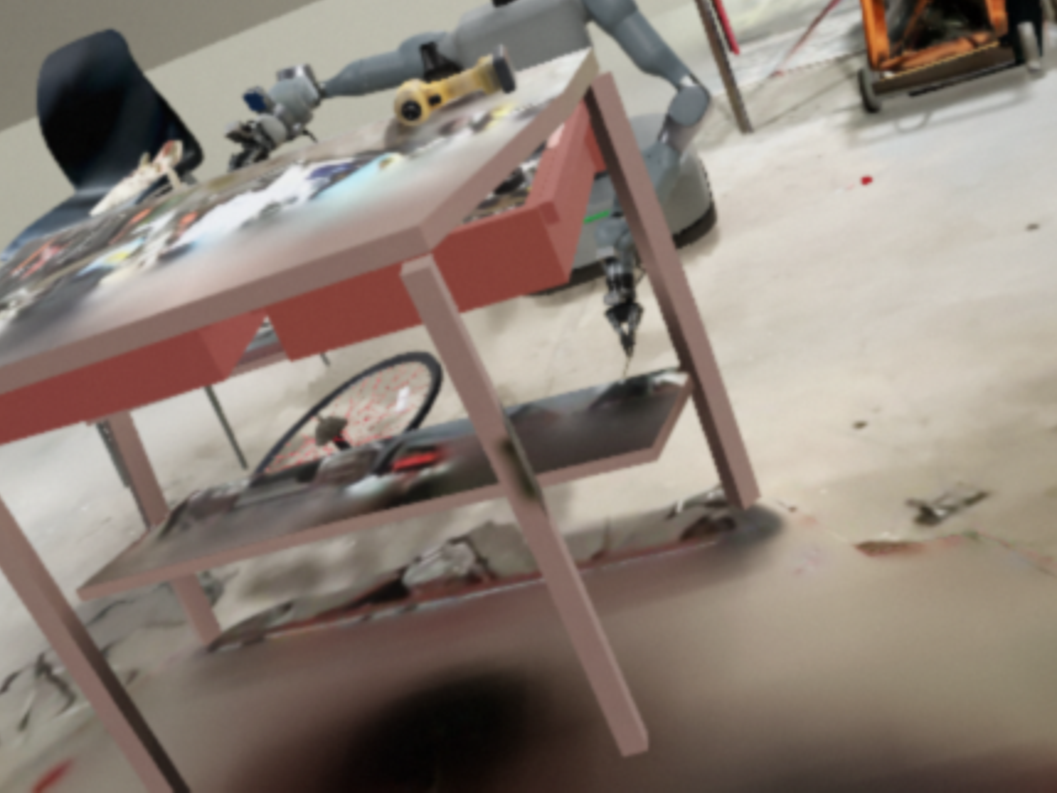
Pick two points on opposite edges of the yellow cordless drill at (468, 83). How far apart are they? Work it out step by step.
Physical span ≈ 19.8 cm
Edges: (394, 112), (512, 66)
Span in pixels = √((512 - 394)² + (112 - 66)²) = 127 px
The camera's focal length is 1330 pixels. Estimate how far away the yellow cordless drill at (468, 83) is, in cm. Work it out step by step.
Distance = focal length × physical span / span in pixels = 1330 × 19.8 / 127 = 207.4 cm
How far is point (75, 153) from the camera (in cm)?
355.4
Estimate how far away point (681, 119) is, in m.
3.06
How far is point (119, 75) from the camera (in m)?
3.37
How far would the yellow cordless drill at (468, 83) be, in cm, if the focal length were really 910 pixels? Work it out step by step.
Distance = focal length × physical span / span in pixels = 910 × 19.8 / 127 = 141.9 cm
